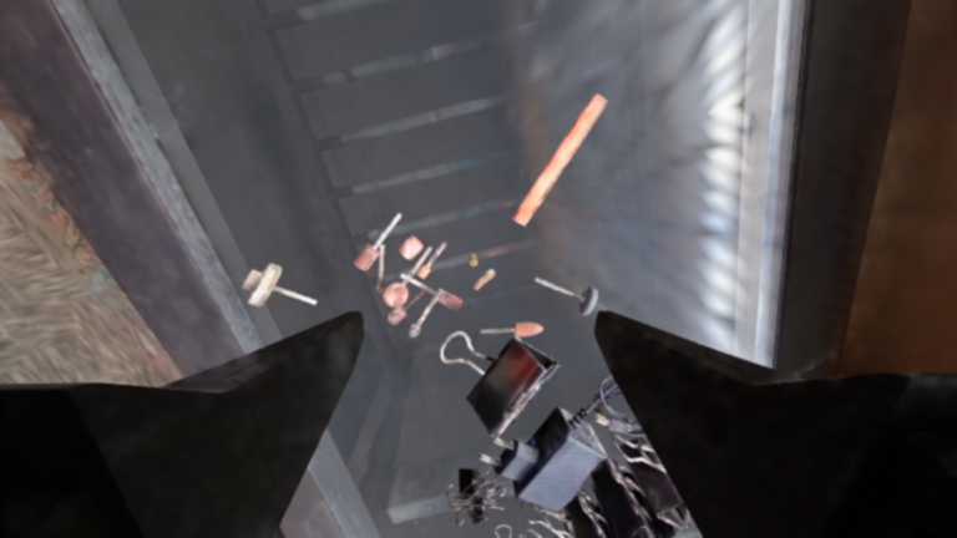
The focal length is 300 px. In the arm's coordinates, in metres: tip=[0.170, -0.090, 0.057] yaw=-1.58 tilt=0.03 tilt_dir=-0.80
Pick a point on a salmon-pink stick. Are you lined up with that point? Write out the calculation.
Salmon-pink stick: pixel (537, 192)
Spot straight below the gripper: (471, 261)
Gap right in the image ≈ 0.038 m
Gap up in the image ≈ 0.044 m
Image right, in the arm's axes = (cos(yaw), sin(yaw)) = (cos(-1.58), sin(-1.58)) = (-0.009, -1.000)
Image up, in the arm's axes = (-sin(yaw), cos(yaw)) = (1.000, -0.009)
Move = gap right × image right + gap up × image up = 0.038 × (-0.009, -1.000) + 0.044 × (1.000, -0.009) = (0.044, -0.038) m
Goal = tip + move = (0.170, -0.090) + (0.044, -0.038) = (0.214, -0.128) m
Length of the move = √(0.044² + (-0.038)²) = 0.058 m
Lined up (within 0.02 m)? 0.058 ≥ 0.02, so no
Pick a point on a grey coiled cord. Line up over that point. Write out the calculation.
Grey coiled cord: pixel (603, 397)
Spot straight below the gripper: (471, 261)
Gap right in the image ≈ 0.095 m
Gap up in the image ≈ -0.099 m
Image right, in the arm's axes = (cos(yaw), sin(yaw)) = (cos(-1.58), sin(-1.58)) = (-0.009, -1.000)
Image up, in the arm's axes = (-sin(yaw), cos(yaw)) = (1.000, -0.009)
Move = gap right × image right + gap up × image up = 0.095 × (-0.009, -1.000) + (-0.099) × (1.000, -0.009) = (-0.100, -0.094) m
Goal = tip + move = (0.170, -0.090) + (-0.100, -0.094) = (0.070, -0.184) m
Length of the move = √((-0.100)² + (-0.094)²) = 0.137 m
Lined up before the move (within 0.02 m)? 0.137 ≥ 0.02, so no
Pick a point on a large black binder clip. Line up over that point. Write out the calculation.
Large black binder clip: pixel (504, 406)
Spot straight below the gripper: (471, 261)
Gap right in the image ≈ 0.021 m
Gap up in the image ≈ -0.094 m
Image right, in the arm's axes = (cos(yaw), sin(yaw)) = (cos(-1.58), sin(-1.58)) = (-0.009, -1.000)
Image up, in the arm's axes = (-sin(yaw), cos(yaw)) = (1.000, -0.009)
Move = gap right × image right + gap up × image up = 0.021 × (-0.009, -1.000) + (-0.094) × (1.000, -0.009) = (-0.094, -0.020) m
Goal = tip + move = (0.170, -0.090) + (-0.094, -0.020) = (0.076, -0.110) m
Length of the move = √((-0.094)² + (-0.020)²) = 0.096 m
Lined up before the move (within 0.02 m)? 0.096 ≥ 0.02, so no
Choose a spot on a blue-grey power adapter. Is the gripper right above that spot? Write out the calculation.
Blue-grey power adapter: pixel (531, 465)
Spot straight below the gripper: (471, 261)
Gap right in the image ≈ 0.044 m
Gap up in the image ≈ -0.152 m
Image right, in the arm's axes = (cos(yaw), sin(yaw)) = (cos(-1.58), sin(-1.58)) = (-0.009, -1.000)
Image up, in the arm's axes = (-sin(yaw), cos(yaw)) = (1.000, -0.009)
Move = gap right × image right + gap up × image up = 0.044 × (-0.009, -1.000) + (-0.152) × (1.000, -0.009) = (-0.152, -0.043) m
Goal = tip + move = (0.170, -0.090) + (-0.152, -0.043) = (0.018, -0.133) m
Length of the move = √((-0.152)² + (-0.043)²) = 0.158 m
Lined up (within 0.02 m)? 0.158 ≥ 0.02, so no
